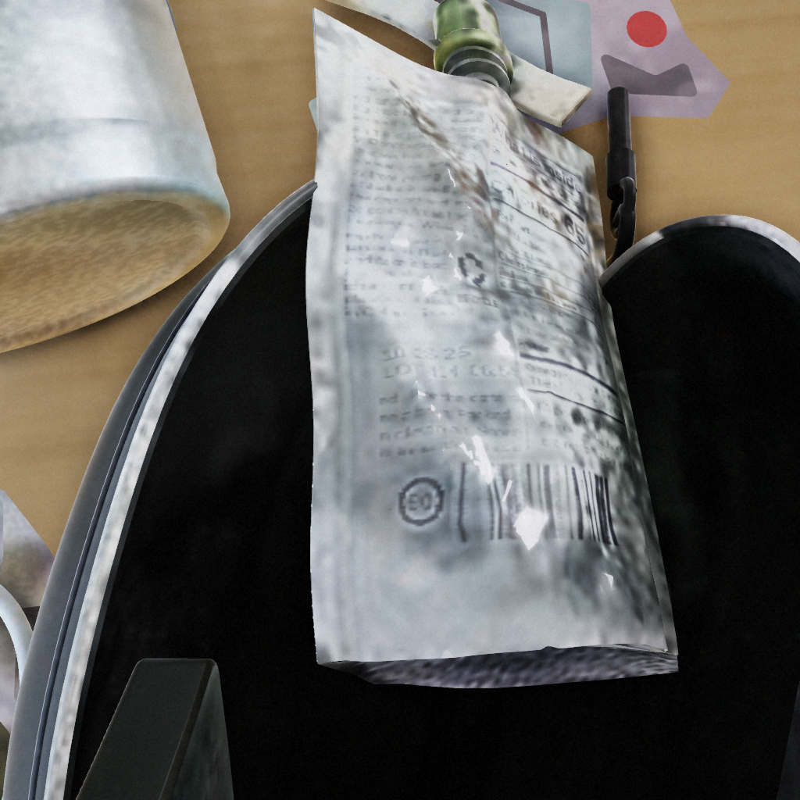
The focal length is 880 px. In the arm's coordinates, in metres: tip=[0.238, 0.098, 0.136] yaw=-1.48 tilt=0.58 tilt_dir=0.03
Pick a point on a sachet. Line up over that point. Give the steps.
Sachet: at (430, 373)
Where the gripper would land: (457, 670)
Error right in the picture: about -0.005 m
Error up in the picture: about 0.043 m
Picture right, in the arm's axes = (cos(yaw), sin(yaw)) = (cos(-1.48), sin(-1.48)) = (0.091, -0.996)
Picture up, in the arm's axes = (-sin(yaw), cos(yaw)) = (0.996, 0.091)
Move = error right * picture right + error up * picture up = -0.005 * (0.091, -0.996) + 0.043 * (0.996, 0.091) = (0.042, 0.009) m
Goal = tip + move = (0.238, 0.098) + (0.042, 0.009) = (0.280, 0.107) m
Length of the move = sqrt(0.042^2 + 0.009^2) = 0.043 m
Lined up to begin with (within 0.02 m)? 0.043 >= 0.02, so no
